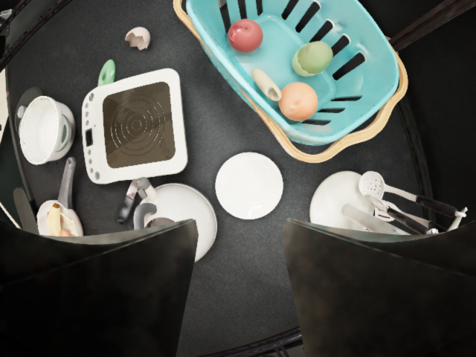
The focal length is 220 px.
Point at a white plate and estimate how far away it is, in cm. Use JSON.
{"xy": [239, 181], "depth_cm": 32.8}
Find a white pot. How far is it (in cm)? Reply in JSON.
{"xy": [41, 120], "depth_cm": 30.4}
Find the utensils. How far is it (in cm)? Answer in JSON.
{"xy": [415, 224], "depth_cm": 14.9}
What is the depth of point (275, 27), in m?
0.301
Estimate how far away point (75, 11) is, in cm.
28.9
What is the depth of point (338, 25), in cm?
22.8
